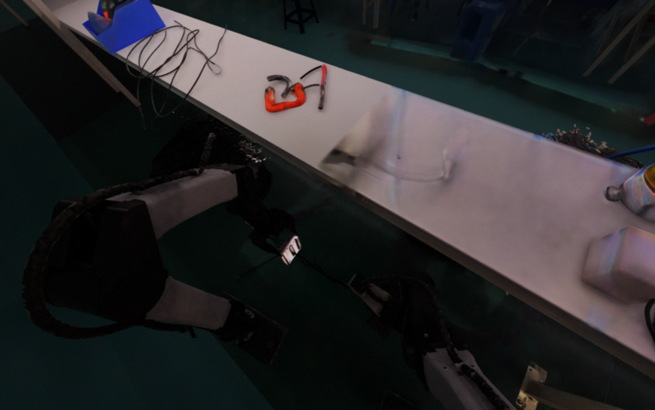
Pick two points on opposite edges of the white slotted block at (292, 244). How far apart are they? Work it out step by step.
Real size ≈ 8.1 cm
Edge pixels: (282, 259), (298, 237)
Apparent size = √((298 − 282)² + (259 − 237)²) = 27 px
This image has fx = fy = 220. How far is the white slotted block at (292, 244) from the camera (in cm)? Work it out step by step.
Distance from the camera = focal length × real size ÷ apparent size = 220 × 8.1 ÷ 27 = 66.0 cm
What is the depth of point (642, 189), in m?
0.308
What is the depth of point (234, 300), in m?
0.451
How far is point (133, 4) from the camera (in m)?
0.736
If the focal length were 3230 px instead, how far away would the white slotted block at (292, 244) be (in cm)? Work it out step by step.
Distance from the camera = focal length × real size ÷ apparent size = 3230 × 8.1 ÷ 27 = 969.0 cm
